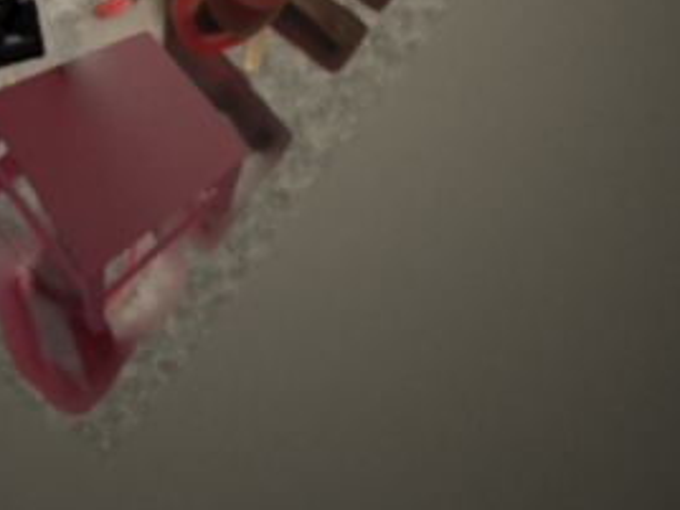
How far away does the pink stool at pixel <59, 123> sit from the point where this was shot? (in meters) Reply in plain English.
I'd say 2.77 m.
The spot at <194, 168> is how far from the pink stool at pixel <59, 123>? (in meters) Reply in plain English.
It's about 0.24 m.
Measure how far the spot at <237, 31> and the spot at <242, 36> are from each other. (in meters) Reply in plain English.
Looks like 0.04 m.
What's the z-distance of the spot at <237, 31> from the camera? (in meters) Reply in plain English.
It's roughly 3.01 m from the lens.
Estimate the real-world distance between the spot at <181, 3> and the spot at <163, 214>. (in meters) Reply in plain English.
It's about 0.47 m.
